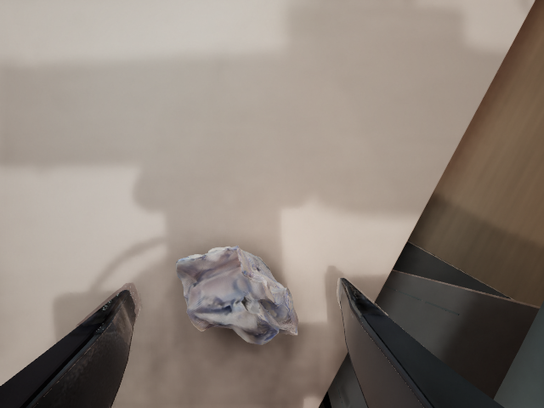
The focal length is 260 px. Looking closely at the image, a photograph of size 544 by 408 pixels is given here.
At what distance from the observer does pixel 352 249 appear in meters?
0.123

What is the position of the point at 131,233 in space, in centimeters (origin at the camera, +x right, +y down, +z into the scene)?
(-6.5, 1.4, 12.0)

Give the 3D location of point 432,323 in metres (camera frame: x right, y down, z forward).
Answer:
(0.251, 0.187, 0.407)

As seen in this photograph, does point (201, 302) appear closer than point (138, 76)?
Yes

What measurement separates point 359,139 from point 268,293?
8.3 cm

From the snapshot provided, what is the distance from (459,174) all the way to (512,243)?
11.81 inches

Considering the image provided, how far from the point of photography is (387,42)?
0.414 feet

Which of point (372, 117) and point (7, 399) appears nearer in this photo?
point (7, 399)

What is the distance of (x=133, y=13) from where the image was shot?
12.2 cm

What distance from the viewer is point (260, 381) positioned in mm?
121

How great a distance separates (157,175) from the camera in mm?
121

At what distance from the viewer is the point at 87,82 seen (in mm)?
121

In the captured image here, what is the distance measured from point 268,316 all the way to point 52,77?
0.143m

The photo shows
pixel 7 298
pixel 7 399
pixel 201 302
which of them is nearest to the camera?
pixel 7 399

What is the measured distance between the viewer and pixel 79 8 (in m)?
0.122

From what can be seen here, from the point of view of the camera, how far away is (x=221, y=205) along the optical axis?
0.400ft

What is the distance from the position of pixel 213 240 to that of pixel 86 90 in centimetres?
9.1
